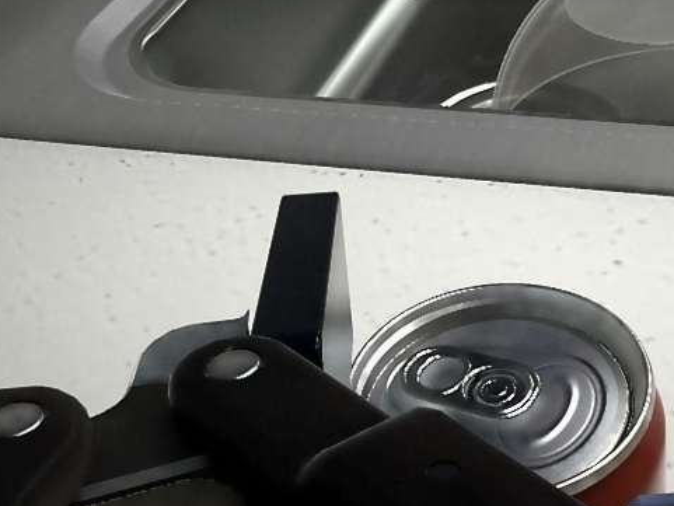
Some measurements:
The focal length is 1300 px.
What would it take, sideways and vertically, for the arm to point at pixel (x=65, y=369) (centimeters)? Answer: Left: 14.0 centimetres, down: 14.0 centimetres.
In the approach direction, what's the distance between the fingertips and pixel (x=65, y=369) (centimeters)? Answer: 18.9 centimetres.
